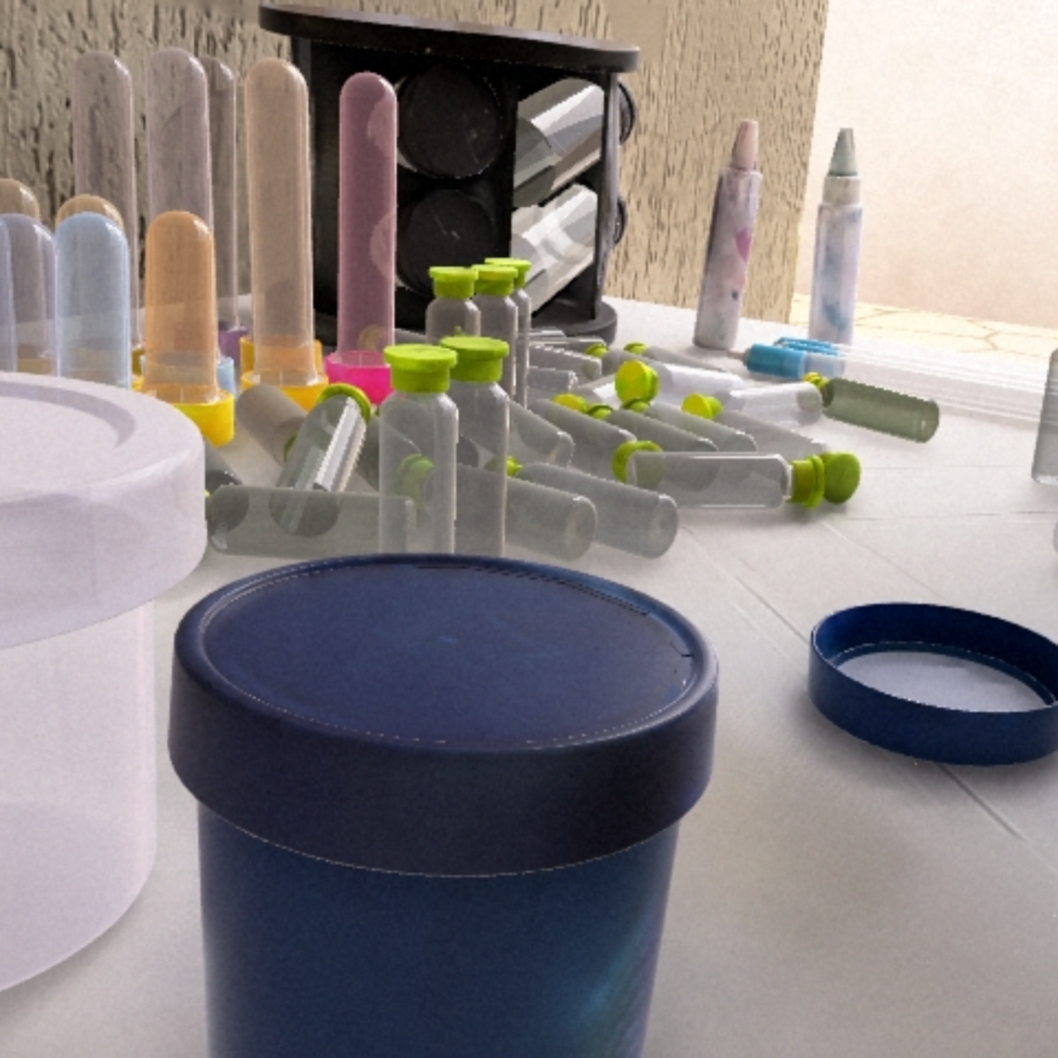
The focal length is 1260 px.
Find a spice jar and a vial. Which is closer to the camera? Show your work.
Spice jar: pixel (463, 117), depth: about 55.8 cm
Vial: pixel (770, 479), depth: about 40.5 cm
Comparison: 40.5 < 55.8
Closer to the camera: vial
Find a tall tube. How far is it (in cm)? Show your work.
Pixel: (355, 221)
Edge pixels: (360, 365), (373, 72)
Apparent size = sqrt((373 - 360)^2 + (365 - 72)^2) = 293 px
True size: about 11.1 cm
Distance = focal length * true size / apparent size = 1260 * 11.1 / 293 = 47.7 cm
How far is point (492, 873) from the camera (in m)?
0.12
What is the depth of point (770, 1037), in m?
0.18
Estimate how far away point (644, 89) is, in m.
1.14
